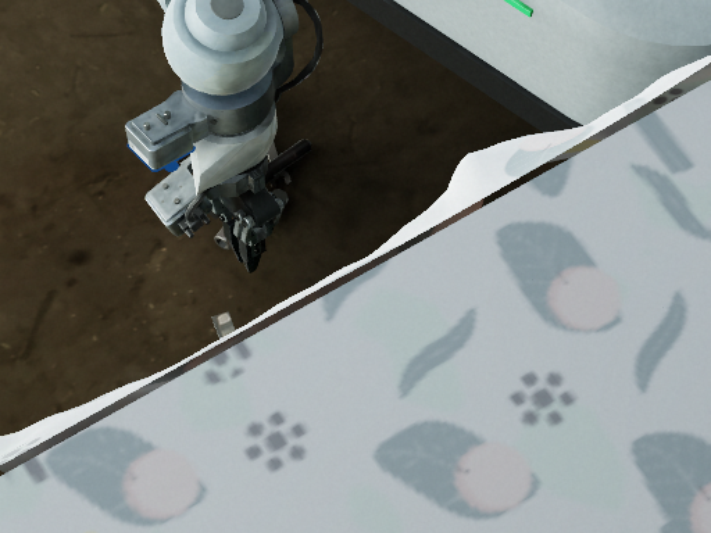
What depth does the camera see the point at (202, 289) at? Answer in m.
2.29 m.
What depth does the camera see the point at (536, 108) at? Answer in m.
2.31 m.
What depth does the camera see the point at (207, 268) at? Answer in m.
2.31 m.
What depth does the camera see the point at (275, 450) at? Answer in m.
1.24 m.
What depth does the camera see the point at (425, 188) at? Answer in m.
2.36 m.
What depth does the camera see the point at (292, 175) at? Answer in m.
2.37 m.
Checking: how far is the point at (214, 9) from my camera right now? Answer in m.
1.82 m.
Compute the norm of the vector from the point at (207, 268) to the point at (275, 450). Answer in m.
1.07 m.
